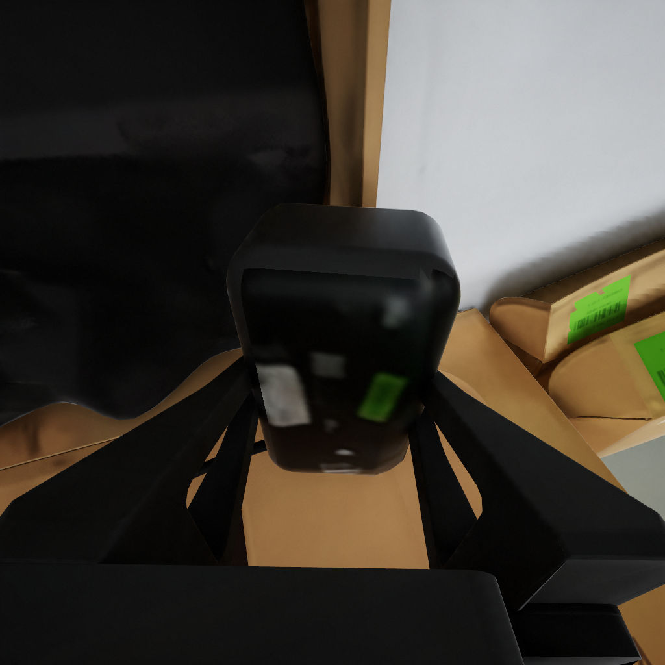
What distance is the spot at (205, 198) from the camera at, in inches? That's 6 in.
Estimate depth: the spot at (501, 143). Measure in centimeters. Roughly 19 cm from the viewpoint.
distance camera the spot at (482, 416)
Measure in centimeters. It's about 7 cm away.
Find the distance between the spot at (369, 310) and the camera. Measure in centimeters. Depth: 7 cm.
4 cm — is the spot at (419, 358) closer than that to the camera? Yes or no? No.
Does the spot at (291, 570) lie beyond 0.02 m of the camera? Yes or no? Yes.
